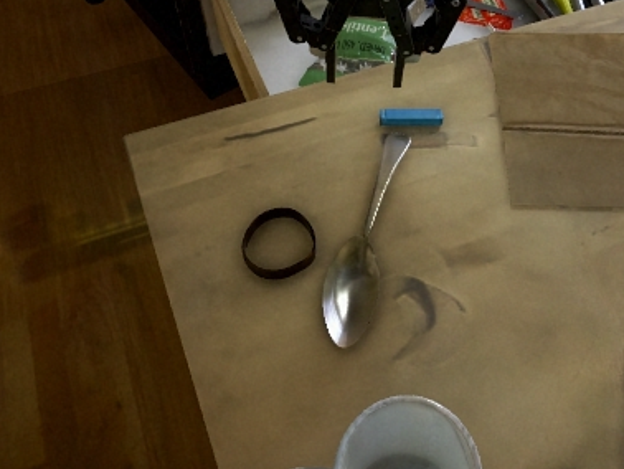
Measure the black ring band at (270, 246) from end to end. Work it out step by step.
Physical size ≈ 5.7 cm
Endpoints: (244, 260), (311, 227)
Apparent size = sqrt((311 - 244)^2 + (260 - 227)^2) = 75 px
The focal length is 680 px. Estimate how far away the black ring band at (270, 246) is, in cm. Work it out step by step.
Distance from the camera = focal length * physical size / apparent size = 680 * 5.7 / 75 = 51.7 cm
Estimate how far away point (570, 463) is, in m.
0.45
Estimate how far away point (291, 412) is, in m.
0.46
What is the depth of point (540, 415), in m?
0.46
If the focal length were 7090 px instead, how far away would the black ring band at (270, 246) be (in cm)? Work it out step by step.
Distance from the camera = focal length * physical size / apparent size = 7090 * 5.7 / 75 = 538.8 cm
